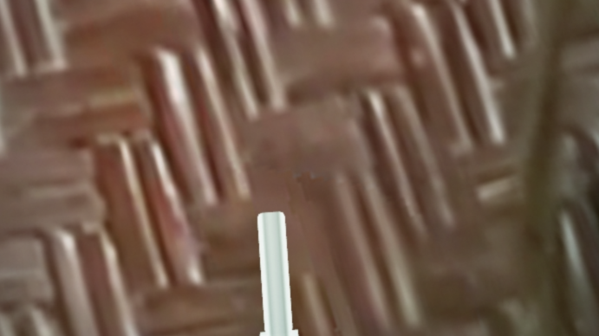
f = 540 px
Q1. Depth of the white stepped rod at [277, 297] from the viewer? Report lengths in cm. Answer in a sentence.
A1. The distance between the camera and the white stepped rod at [277, 297] comes out to 10.7cm.

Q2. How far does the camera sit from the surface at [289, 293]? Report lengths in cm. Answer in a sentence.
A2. The range from the camera to the surface at [289, 293] is 10.7cm.

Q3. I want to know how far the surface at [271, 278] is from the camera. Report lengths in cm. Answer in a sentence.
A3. Seen from the camera, the surface at [271, 278] lies at a depth of 10.7cm.

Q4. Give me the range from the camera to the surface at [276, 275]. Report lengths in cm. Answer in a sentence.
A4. The camera is separated from the surface at [276, 275] by 10.7cm.

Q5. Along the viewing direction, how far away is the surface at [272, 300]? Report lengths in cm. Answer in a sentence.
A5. Judging by eye, the surface at [272, 300] is 10.7cm from the camera.

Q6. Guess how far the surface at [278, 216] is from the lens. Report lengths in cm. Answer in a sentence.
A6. The depth of the surface at [278, 216] is 10.8cm.

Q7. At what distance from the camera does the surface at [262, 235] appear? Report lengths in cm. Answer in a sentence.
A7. Measured from the camera, the surface at [262, 235] is 10.8cm away.

